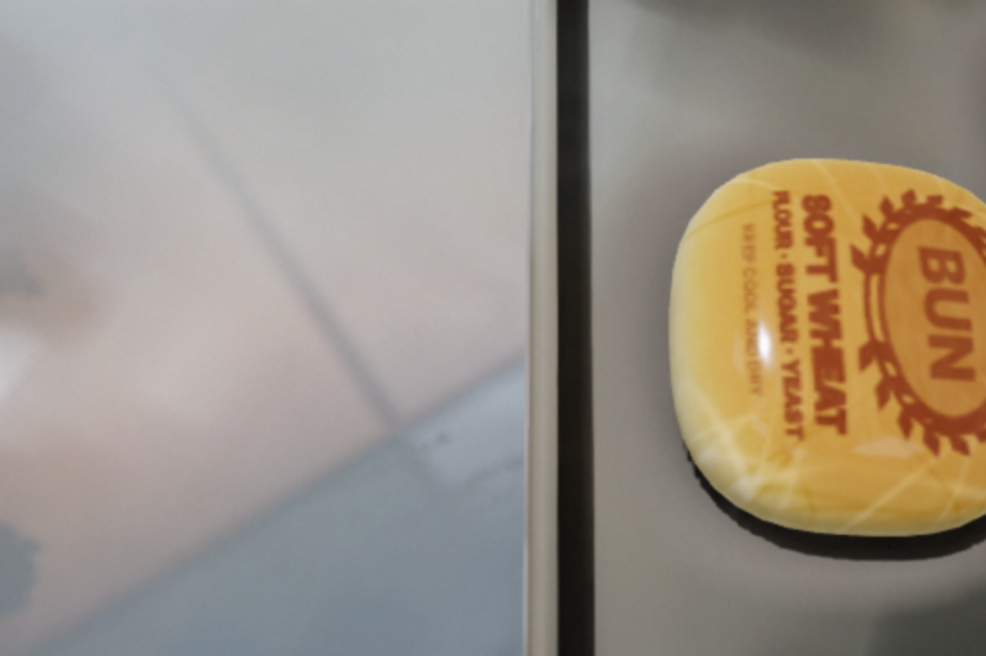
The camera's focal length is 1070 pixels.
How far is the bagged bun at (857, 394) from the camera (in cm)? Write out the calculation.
Actual size: about 9.2 cm
Edges: (857, 160), (857, 534)
Size in pixels = 534 - 160 = 374 px
Distance from the camera = focal length * actual size / size in pixels = 1070 * 9.2 / 374 = 26.3 cm
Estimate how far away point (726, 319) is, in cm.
24.8
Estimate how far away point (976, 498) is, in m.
0.250
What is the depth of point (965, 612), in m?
0.270
